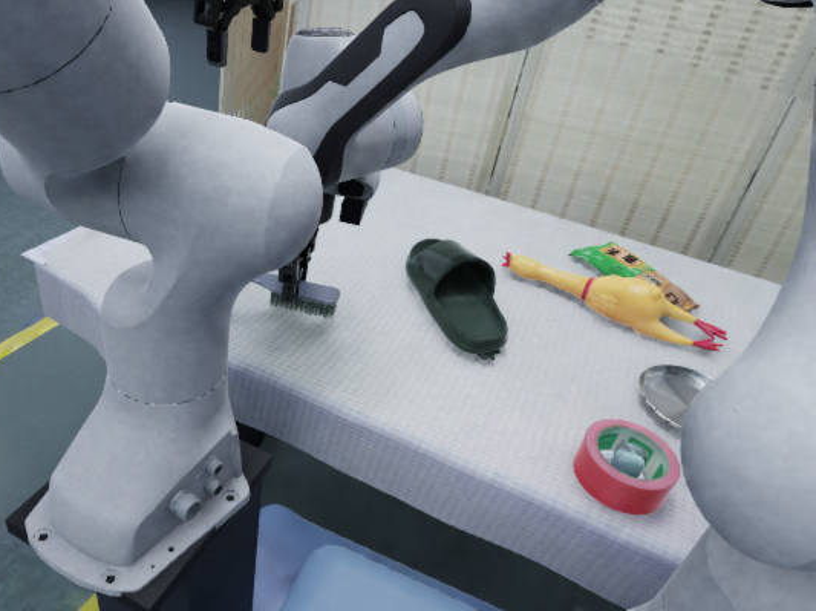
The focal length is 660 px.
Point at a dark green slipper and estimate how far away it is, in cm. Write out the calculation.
Pixel: (466, 319)
Edge pixels: (430, 315), (496, 276)
Span in the image = √((496 − 430)² + (315 − 276)²) = 77 px
Physical span ≈ 12.1 cm
Distance from the camera = focal length × physical span / span in the image = 660 × 12.1 / 77 = 103.7 cm
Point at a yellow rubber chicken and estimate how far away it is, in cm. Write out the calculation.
Pixel: (610, 297)
Edge pixels: (605, 316), (624, 277)
Span in the image = √((624 − 605)² + (316 − 277)²) = 43 px
Physical span ≈ 6.6 cm
Distance from the camera = focal length × physical span / span in the image = 660 × 6.6 / 43 = 101.3 cm
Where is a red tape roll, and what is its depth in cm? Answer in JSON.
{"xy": [645, 499], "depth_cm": 70.7}
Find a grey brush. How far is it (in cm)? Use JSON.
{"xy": [328, 297], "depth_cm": 89.3}
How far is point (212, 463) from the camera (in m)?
0.619
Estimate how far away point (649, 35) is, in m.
1.207
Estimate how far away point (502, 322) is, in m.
0.941
